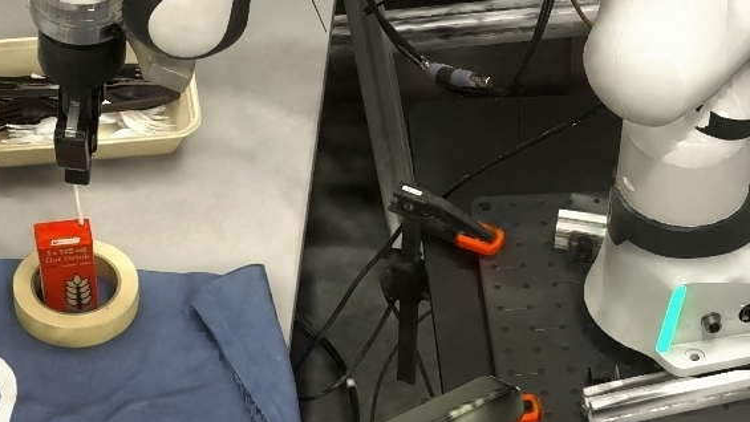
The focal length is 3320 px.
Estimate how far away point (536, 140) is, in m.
2.933
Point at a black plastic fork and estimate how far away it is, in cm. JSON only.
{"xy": [40, 109], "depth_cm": 313.3}
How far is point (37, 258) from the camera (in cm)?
299.6
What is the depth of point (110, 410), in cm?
290.2
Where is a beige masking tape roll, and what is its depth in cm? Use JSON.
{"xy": [32, 312], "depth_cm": 295.0}
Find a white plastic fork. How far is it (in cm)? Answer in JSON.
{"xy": [141, 121], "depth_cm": 314.3}
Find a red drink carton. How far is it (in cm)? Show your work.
Location: (72, 284)
Opposite edges: (40, 268), (94, 262)
Apparent size = √((94 - 40)² + (268 - 262)²) = 54 px
Real size ≈ 4.8 cm
Depth = focal length · real size / apparent size = 3320 · 4.8 / 54 = 295.1 cm
